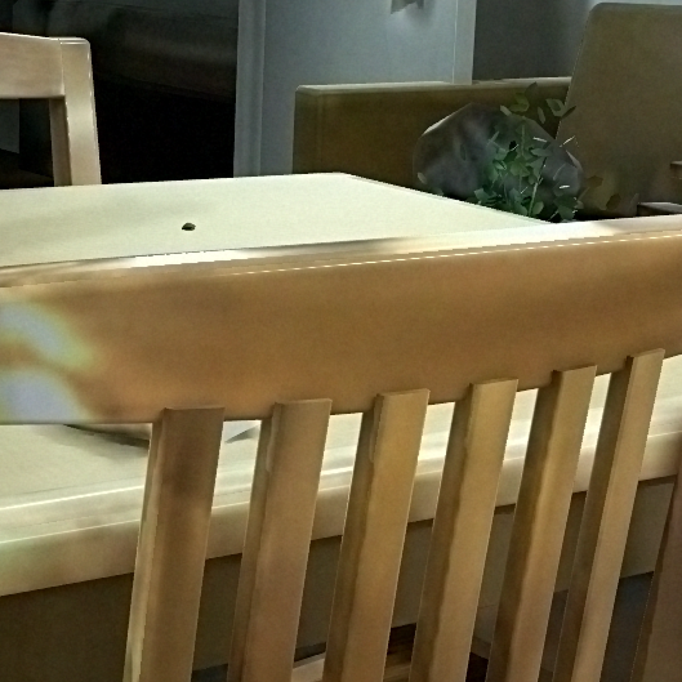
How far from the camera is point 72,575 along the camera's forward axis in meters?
0.795

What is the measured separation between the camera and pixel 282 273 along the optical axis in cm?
73.4

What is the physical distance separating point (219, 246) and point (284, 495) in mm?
618

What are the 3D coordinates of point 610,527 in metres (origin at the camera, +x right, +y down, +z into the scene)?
(0.118, 0.082, 0.883)

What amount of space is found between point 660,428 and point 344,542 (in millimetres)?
239

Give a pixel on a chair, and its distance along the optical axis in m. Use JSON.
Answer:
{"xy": [481, 337], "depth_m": 0.793}

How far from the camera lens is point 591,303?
0.824 m

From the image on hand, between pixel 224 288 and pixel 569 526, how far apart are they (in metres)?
0.349

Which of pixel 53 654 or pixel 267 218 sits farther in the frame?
pixel 267 218

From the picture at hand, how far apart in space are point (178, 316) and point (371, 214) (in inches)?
32.45

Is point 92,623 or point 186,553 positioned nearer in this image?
point 186,553

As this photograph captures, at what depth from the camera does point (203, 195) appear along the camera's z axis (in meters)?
1.590

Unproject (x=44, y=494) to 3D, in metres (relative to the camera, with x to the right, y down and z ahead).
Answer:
(-0.118, 0.061, 0.805)

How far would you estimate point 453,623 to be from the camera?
2.748ft

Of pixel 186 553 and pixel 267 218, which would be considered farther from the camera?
pixel 267 218

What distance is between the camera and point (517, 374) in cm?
81.2

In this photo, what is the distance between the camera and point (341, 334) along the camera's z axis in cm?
75.5

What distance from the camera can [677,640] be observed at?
1.003 m
